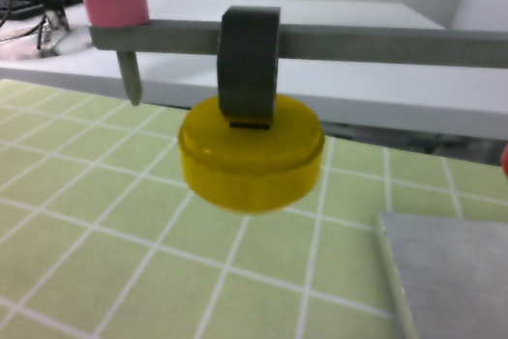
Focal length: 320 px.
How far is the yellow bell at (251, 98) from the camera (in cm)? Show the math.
Physical size ≈ 5.5 cm
Opposite edges: (251, 6), (251, 215)
Size in pixels = 215 - 6 = 209 px
Depth = focal length * physical size / size in pixels = 320 * 5.5 / 209 = 8.4 cm
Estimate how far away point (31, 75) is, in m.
0.392
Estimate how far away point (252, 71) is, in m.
0.074
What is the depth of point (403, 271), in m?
0.139
